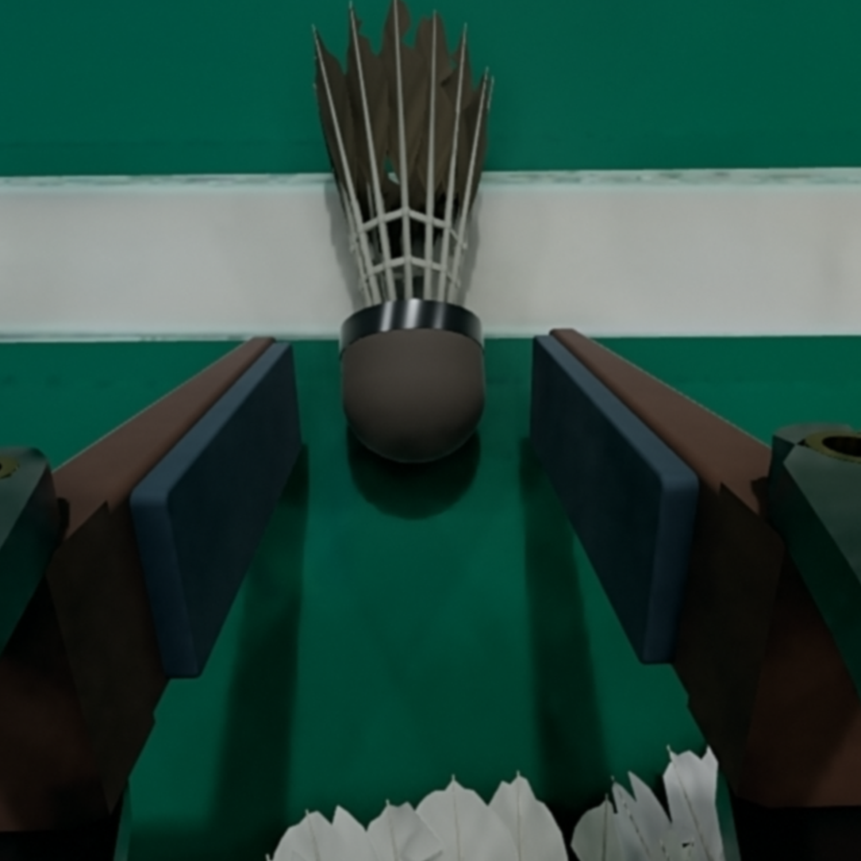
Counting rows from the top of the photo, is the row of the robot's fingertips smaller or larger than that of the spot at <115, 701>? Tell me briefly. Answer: The row number is smaller for the robot's fingertips.
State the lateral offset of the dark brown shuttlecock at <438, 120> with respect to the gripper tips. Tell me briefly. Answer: Probably 0.5 centimetres right.
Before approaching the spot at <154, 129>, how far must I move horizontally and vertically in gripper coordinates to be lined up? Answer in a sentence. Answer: Move 6.2 centimetres left and 4.8 centimetres up.
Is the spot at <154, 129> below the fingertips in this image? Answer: No.
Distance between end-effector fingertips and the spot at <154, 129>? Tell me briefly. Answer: Estimated at 10.0 centimetres.
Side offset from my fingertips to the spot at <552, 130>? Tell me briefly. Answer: Roughly 3.3 centimetres right.
